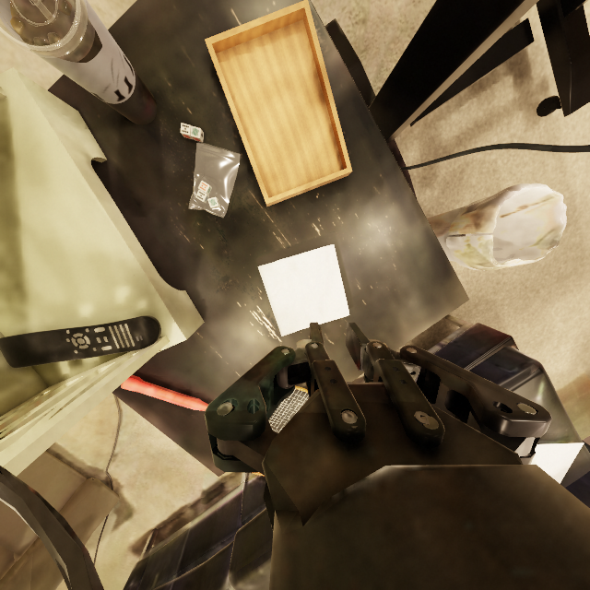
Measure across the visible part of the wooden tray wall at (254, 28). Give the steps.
Actual span ≈ 15.4 cm
Edges: (212, 45), (304, 9)
Span in the image = √((304 - 212)² + (45 - 9)²) = 99 px
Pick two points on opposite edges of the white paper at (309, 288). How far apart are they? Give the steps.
Actual span ≈ 16.6 cm
Edges: (269, 301), (341, 279)
Span in the image = √((341 - 269)² + (301 - 279)²) = 75 px
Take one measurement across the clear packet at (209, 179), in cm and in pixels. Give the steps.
Actual span ≈ 7.3 cm
Edges: (193, 175), (234, 185)
Span in the image = √((234 - 193)² + (185 - 175)²) = 42 px
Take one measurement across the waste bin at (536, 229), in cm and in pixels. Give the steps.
Actual span ≈ 19.2 cm
Edges: (490, 196), (517, 265)
Span in the image = √((517 - 490)² + (265 - 196)²) = 74 px
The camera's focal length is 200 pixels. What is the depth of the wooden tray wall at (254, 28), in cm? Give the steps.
Depth = focal length · actual span / span in the image = 200 · 15.4 / 99 = 31.1 cm
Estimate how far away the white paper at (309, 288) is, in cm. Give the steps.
Depth = focal length · actual span / span in the image = 200 · 16.6 / 75 = 44.3 cm
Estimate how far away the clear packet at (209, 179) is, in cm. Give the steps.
Depth = focal length · actual span / span in the image = 200 · 7.3 / 42 = 34.8 cm
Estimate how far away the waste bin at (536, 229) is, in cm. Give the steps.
Depth = focal length · actual span / span in the image = 200 · 19.2 / 74 = 51.9 cm
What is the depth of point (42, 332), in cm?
30.7
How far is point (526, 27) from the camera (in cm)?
64.5
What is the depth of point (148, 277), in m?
0.328
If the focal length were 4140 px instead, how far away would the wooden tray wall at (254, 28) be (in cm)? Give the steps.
Depth = focal length · actual span / span in the image = 4140 · 15.4 / 99 = 644.0 cm
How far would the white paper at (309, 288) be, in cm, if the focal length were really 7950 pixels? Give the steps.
Depth = focal length · actual span / span in the image = 7950 · 16.6 / 75 = 1759.6 cm
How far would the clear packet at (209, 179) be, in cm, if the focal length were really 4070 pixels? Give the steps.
Depth = focal length · actual span / span in the image = 4070 · 7.3 / 42 = 707.4 cm
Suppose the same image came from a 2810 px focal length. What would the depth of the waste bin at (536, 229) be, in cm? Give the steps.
Depth = focal length · actual span / span in the image = 2810 · 19.2 / 74 = 729.1 cm
